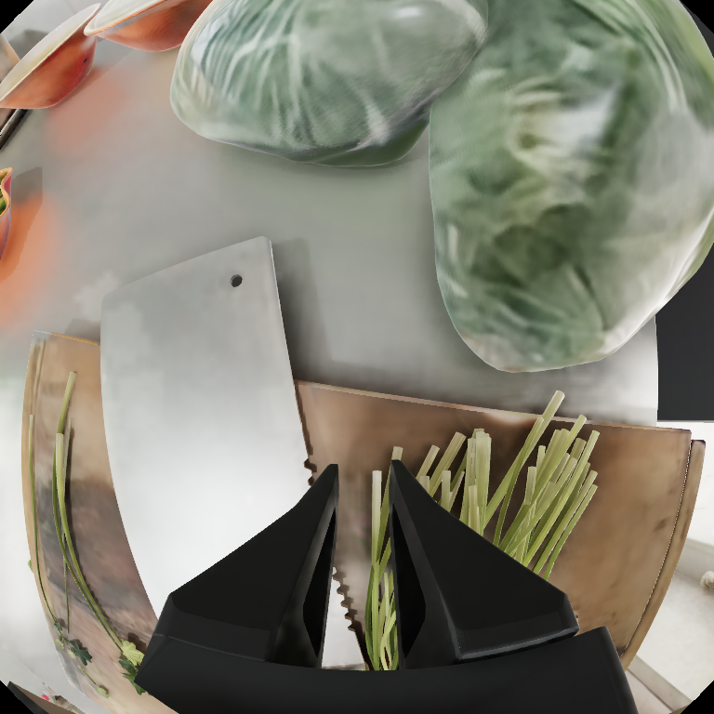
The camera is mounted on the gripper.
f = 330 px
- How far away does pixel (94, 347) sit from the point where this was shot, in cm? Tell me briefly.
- Close to 13.1 cm.
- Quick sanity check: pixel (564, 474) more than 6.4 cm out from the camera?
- Yes
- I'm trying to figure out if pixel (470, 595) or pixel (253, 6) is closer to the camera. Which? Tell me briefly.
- Pixel (470, 595).
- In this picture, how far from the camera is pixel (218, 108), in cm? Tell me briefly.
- Close to 11.8 cm.
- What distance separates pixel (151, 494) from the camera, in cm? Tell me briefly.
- Approximately 11.8 cm.
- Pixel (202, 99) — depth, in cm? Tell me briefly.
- Approximately 11.8 cm.
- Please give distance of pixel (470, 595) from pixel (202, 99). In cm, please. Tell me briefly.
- Approximately 20.5 cm.
